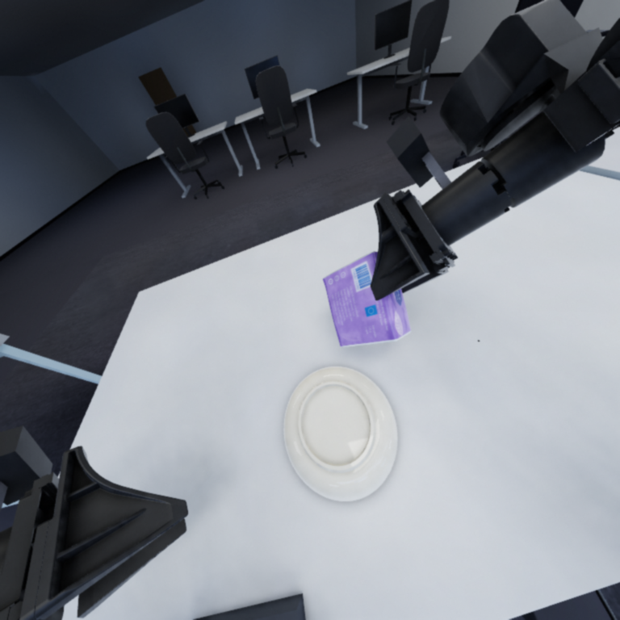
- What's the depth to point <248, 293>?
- 52.5 cm
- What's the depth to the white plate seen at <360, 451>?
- 24.6 cm
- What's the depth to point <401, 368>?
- 31.9 cm
